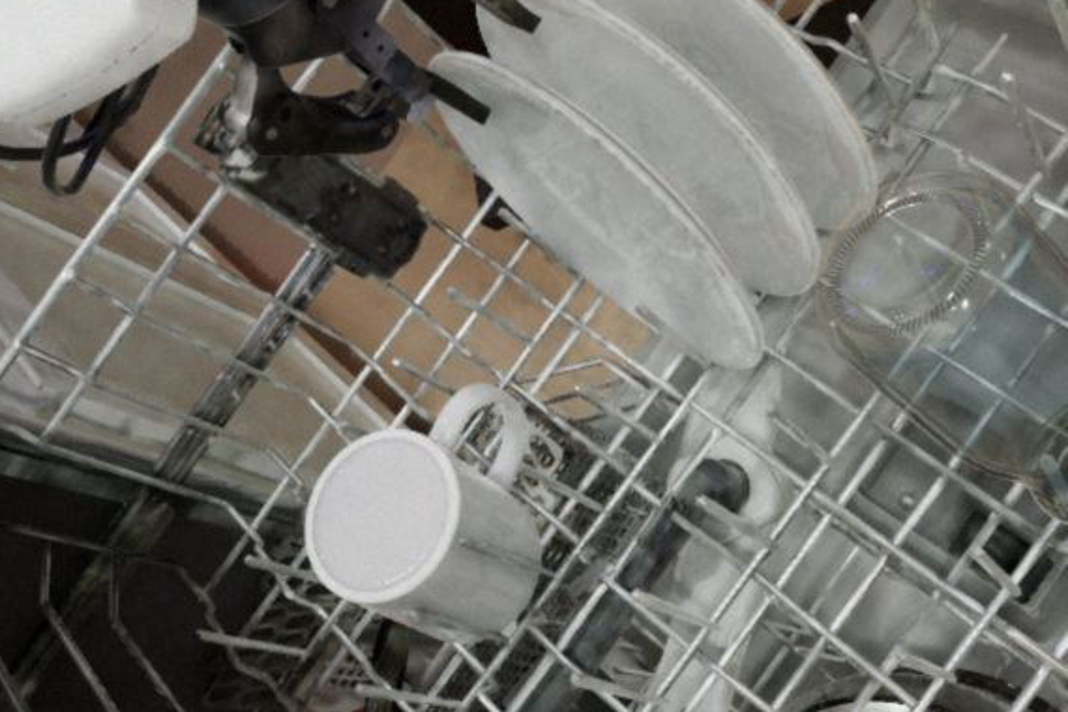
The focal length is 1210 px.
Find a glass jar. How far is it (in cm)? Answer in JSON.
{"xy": [990, 293], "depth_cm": 37.8}
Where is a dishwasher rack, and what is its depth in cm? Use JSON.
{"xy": [718, 474], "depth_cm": 57.1}
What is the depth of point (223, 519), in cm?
78.4
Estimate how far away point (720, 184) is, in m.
0.555
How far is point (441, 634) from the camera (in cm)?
59.2
